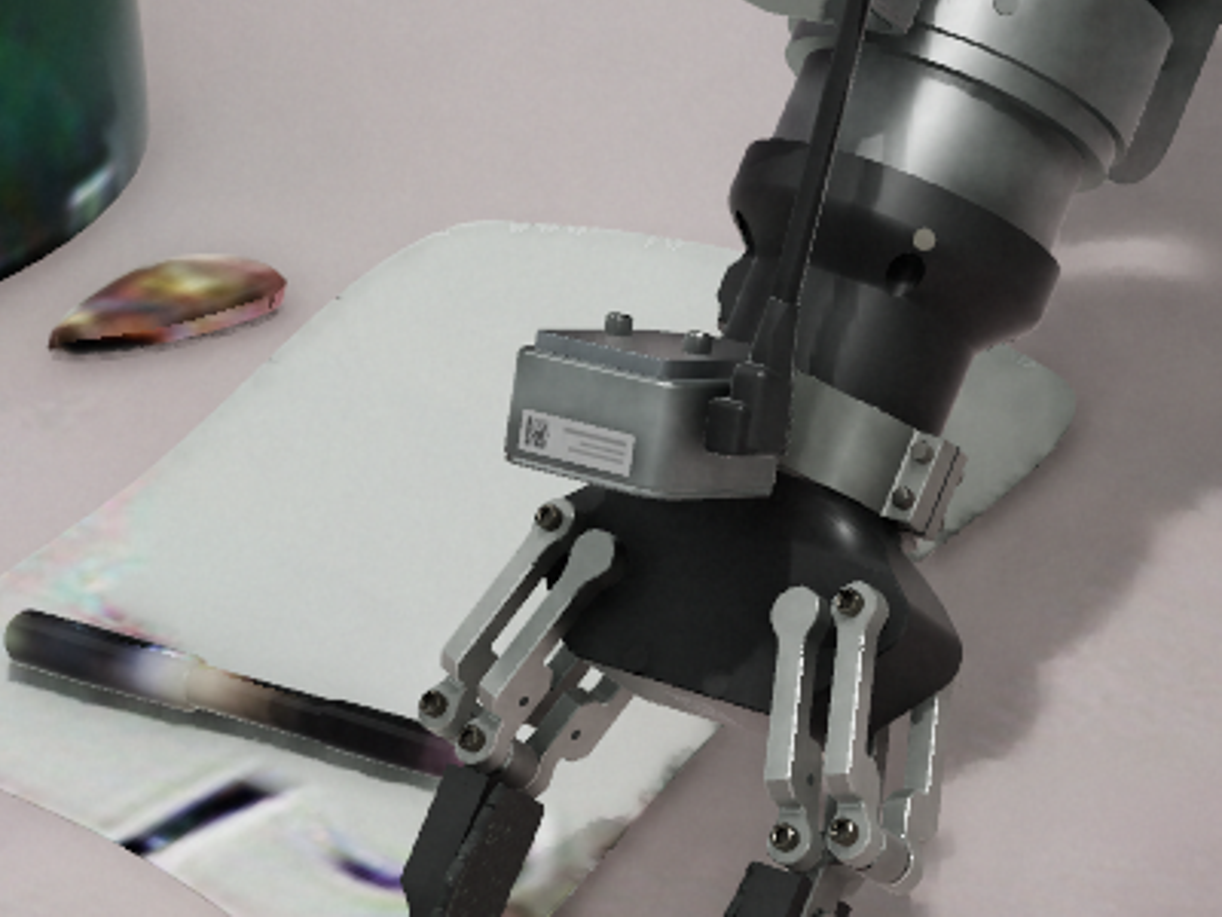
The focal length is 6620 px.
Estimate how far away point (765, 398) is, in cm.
127.8
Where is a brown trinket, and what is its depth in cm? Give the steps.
Pixel: (184, 285)
Opposite edges: (52, 328), (279, 272)
Apparent size = sqrt((279 - 52)**2 + (328 - 272)**2) = 234 px
Actual size ~ 5.9 cm
Depth = focal length * actual size / apparent size = 6620 * 5.9 / 234 = 166.9 cm
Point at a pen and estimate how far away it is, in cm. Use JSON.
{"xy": [230, 701], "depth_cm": 148.7}
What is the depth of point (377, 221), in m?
1.67
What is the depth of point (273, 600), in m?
1.53
